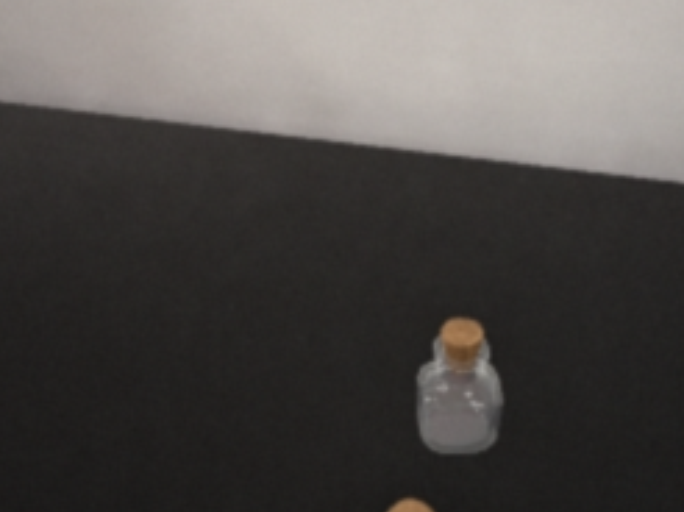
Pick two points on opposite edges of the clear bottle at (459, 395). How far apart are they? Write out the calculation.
Actual size ≈ 1.6 cm
Edge pixels: (417, 395), (500, 395)
Size in the image = 500 - 417 = 83 px
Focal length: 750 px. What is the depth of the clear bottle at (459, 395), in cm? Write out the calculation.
Distance = focal length × actual size / size in the image = 750 × 1.6 / 83 = 14.5 cm
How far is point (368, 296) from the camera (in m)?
0.196
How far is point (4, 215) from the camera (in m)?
0.236
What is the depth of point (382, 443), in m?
0.156
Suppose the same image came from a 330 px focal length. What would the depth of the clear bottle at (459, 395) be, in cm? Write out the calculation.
Distance = focal length × actual size / size in the image = 330 × 1.6 / 83 = 6.4 cm
